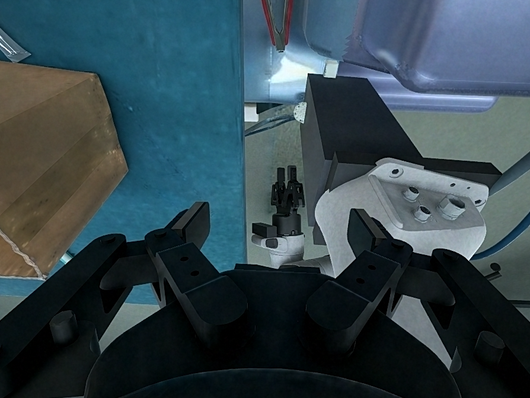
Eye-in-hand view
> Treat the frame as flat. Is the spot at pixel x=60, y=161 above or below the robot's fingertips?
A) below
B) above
B
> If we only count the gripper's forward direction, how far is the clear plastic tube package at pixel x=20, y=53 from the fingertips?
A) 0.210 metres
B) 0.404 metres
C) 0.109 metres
C
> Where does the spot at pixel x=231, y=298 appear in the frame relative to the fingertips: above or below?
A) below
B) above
A
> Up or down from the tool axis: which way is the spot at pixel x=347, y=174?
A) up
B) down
B
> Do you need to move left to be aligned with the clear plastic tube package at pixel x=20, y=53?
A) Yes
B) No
A
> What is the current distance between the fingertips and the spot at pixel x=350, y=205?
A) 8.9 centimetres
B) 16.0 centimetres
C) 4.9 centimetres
B
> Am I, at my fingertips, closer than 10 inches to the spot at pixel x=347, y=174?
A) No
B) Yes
B
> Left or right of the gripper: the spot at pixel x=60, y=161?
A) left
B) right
A
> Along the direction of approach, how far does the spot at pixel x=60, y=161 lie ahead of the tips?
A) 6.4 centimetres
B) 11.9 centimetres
A
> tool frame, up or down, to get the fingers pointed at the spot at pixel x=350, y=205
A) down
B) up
A
